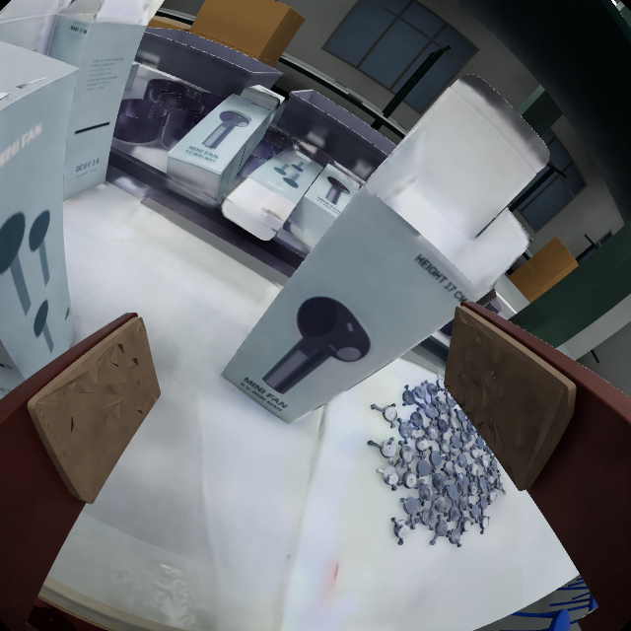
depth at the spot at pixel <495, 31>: 303 millimeters
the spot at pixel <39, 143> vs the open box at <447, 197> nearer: the spot at pixel <39, 143>
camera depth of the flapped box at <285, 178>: 368 millimeters
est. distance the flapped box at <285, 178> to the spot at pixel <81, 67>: 281 millimeters
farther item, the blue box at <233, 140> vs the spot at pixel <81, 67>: the blue box at <233, 140>
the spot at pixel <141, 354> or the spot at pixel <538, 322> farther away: the spot at pixel <538, 322>
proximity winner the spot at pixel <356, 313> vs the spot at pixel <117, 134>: the spot at pixel <356, 313>
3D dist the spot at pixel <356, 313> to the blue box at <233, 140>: 293 millimeters
